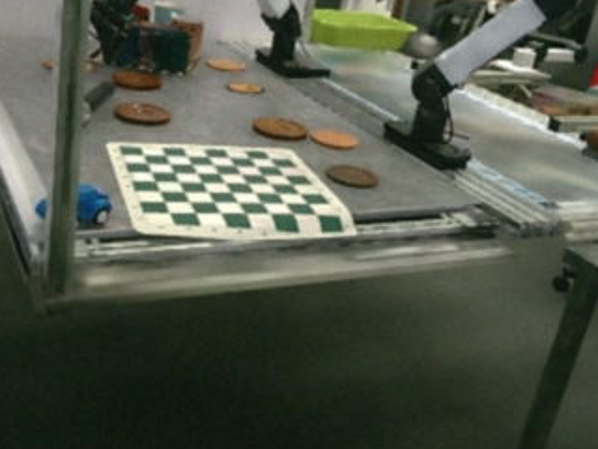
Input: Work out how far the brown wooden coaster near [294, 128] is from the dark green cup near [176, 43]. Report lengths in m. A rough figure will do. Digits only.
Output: 0.4
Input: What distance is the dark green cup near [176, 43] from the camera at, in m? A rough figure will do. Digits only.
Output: 1.7
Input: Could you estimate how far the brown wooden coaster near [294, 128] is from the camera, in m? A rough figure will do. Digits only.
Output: 1.5
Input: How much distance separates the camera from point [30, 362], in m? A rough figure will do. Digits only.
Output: 1.9
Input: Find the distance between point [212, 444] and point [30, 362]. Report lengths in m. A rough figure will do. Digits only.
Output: 0.5
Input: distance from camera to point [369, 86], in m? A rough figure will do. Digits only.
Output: 1.9
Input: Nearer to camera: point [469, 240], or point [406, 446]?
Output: point [469, 240]
